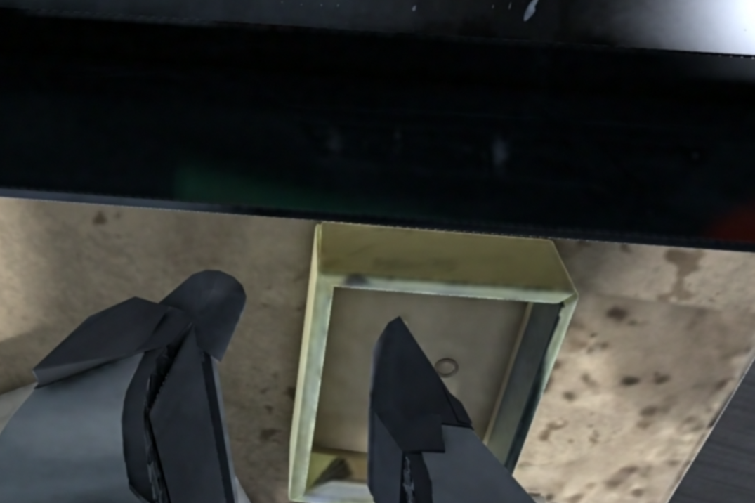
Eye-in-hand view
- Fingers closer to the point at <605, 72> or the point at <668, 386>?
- the point at <605, 72>
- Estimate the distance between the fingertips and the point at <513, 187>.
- about 0.064 m
